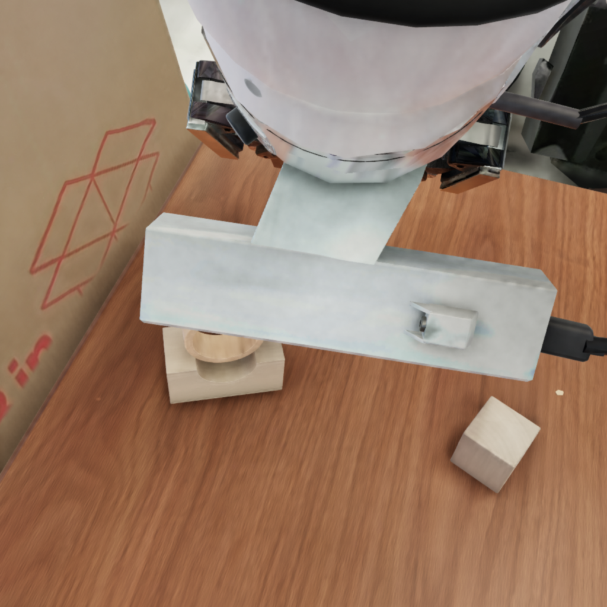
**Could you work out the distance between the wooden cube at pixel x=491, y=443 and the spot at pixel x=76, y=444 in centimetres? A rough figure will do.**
21

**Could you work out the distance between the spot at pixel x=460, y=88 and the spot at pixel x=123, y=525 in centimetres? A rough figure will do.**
27

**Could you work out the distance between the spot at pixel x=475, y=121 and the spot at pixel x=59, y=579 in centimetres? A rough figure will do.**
26

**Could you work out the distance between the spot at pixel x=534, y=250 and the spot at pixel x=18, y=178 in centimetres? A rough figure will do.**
32

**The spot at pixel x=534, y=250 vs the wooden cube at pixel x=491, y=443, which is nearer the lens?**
wooden cube at pixel x=491, y=443

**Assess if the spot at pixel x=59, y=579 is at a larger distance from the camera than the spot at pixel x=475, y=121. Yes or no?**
Yes

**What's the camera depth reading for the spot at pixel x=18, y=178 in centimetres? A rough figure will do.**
36

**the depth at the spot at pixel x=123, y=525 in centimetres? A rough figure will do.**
33

